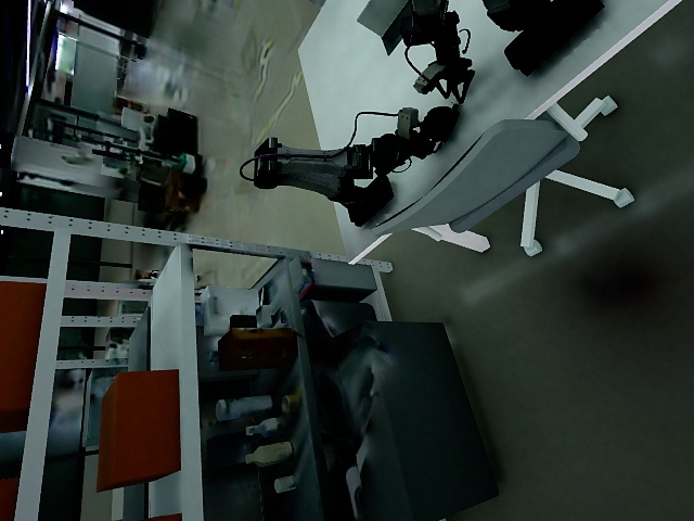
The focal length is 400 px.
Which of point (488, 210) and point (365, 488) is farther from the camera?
point (365, 488)

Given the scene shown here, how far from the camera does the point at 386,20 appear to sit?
1.37 meters

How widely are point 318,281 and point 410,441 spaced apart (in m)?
0.77

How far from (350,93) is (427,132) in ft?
2.06

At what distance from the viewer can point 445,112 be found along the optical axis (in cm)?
106.0

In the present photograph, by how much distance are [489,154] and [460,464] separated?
126.0 centimetres

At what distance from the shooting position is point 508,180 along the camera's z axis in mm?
1167

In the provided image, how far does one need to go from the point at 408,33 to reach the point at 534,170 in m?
0.54

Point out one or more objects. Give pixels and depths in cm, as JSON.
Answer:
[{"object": "chair", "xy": [488, 185], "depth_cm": 111.3}, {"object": "rectangular panel", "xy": [378, 15], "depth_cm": 135.7}, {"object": "dark grey crate", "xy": [423, 429], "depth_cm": 156.2}]

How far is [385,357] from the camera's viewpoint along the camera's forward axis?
1628mm

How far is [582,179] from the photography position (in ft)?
4.62

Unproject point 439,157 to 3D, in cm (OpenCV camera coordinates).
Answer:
(26.5, -29.3, 113.6)

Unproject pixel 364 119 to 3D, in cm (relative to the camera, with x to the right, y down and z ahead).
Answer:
(6.5, -51.1, 144.7)

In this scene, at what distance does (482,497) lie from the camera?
1.57 meters

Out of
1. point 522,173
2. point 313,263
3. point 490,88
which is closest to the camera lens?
point 490,88

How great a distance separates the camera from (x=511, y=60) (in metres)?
0.93

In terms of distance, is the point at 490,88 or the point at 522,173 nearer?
the point at 490,88

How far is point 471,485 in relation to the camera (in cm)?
156.3
